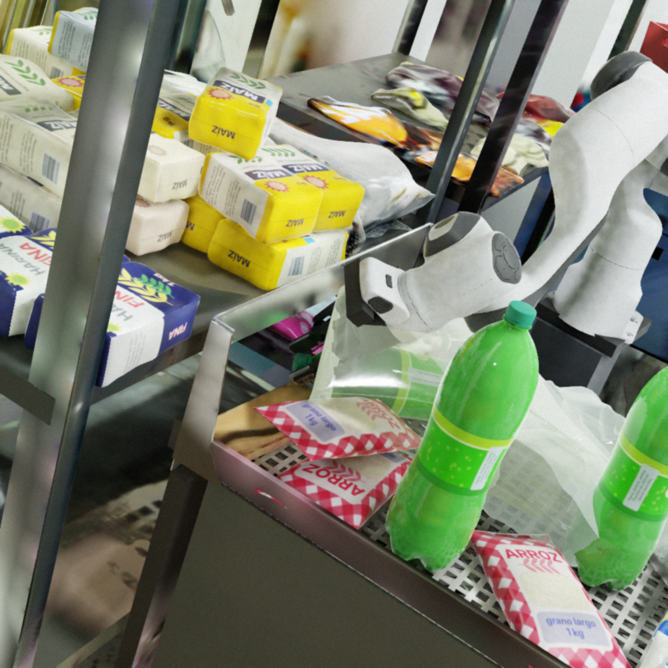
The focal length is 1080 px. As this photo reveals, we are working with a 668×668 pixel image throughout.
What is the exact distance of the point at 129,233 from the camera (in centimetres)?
137.5

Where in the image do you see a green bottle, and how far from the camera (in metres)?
[502, 364], 1.142 metres

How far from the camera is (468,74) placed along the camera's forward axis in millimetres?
1738

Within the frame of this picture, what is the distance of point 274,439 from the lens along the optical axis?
1.395 meters

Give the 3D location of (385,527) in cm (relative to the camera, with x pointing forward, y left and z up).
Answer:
(133.0, -6.3, -23.8)

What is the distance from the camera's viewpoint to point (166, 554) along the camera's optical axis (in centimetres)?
138.3

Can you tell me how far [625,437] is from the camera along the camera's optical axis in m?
1.273

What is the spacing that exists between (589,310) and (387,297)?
2.439ft

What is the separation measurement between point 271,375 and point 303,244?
165.0cm

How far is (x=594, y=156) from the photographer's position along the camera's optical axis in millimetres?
1449

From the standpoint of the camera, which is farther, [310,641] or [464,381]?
[310,641]

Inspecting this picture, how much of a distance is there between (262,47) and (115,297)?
3.523 feet

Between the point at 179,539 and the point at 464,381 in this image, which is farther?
the point at 179,539

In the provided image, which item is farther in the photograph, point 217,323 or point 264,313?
point 264,313

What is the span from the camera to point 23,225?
124.9 cm

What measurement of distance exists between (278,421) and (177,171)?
0.349 metres

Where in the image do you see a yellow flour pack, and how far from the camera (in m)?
(233, 189), 1.383 m

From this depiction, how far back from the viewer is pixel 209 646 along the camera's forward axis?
1392 mm

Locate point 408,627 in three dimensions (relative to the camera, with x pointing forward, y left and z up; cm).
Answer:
(122.1, -8.5, -33.3)
